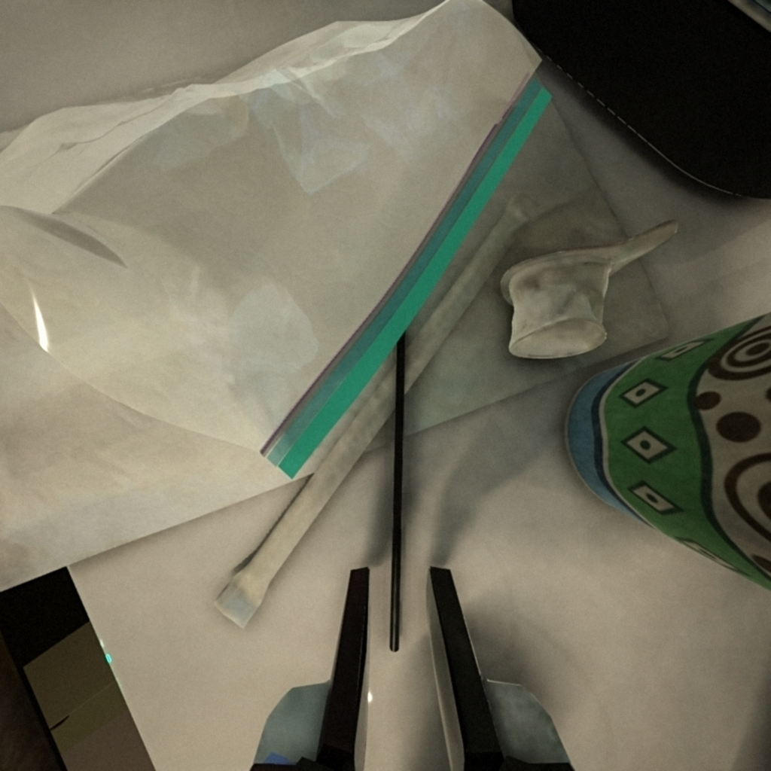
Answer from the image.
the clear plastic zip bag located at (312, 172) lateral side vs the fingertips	Left.
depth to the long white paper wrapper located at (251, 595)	88 millimeters.
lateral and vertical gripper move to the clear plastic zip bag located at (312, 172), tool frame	26 millimeters left, then 131 millimeters up.
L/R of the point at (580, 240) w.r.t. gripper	Right.
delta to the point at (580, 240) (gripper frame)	81 millimeters right, then 125 millimeters up, then 49 millimeters forward.
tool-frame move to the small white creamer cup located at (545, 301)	45 millimeters right, then 94 millimeters up, then 11 millimeters forward.
